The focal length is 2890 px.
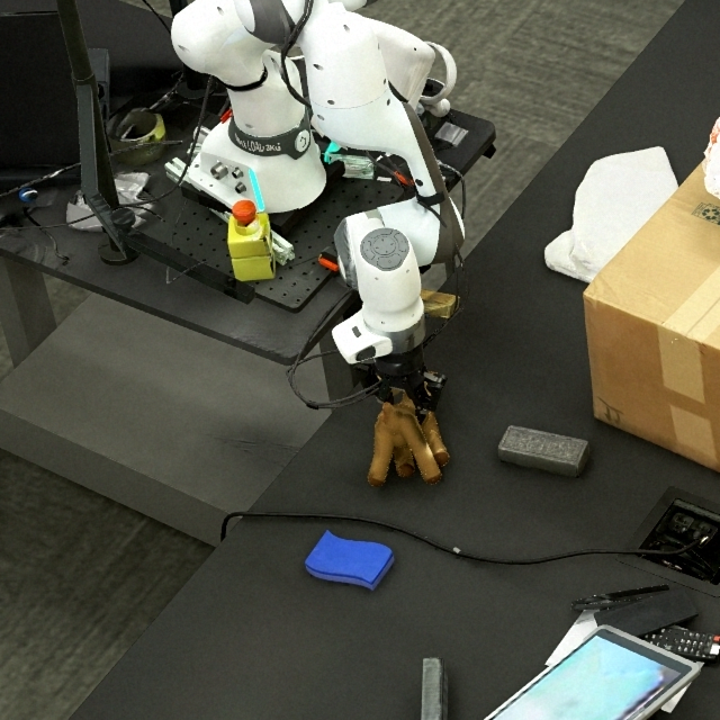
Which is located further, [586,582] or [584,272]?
[584,272]

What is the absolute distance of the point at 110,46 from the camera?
4908 mm

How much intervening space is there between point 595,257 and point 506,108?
1.497 m

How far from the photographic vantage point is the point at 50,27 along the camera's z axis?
4428 millimetres

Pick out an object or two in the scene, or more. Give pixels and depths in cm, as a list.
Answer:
- yellow stop switch [246, 248]: 438.6 cm
- wavy blue block [361, 569]: 412.2 cm
- brown plush toy [399, 439]: 422.9 cm
- grey block [538, 447]: 423.4 cm
- tape roll [146, 124]: 469.7 cm

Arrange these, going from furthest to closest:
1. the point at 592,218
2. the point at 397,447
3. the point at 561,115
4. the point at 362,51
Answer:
the point at 561,115
the point at 592,218
the point at 397,447
the point at 362,51

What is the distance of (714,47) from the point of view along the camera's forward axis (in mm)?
4882

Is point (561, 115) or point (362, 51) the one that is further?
point (561, 115)

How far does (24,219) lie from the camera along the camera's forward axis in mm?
4616

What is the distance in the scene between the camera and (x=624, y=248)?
4173 millimetres

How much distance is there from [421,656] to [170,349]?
1356mm

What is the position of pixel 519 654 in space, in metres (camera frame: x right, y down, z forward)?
(0.221, 0.408, 4.002)

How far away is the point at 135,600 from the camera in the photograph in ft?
16.841

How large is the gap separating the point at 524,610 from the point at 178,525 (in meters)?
1.153

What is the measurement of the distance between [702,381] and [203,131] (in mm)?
980

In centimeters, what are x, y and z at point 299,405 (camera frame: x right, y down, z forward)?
(-10.6, 8.0, 508.9)

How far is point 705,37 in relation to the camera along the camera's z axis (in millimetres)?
4904

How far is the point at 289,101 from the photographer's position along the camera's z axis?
14.279ft
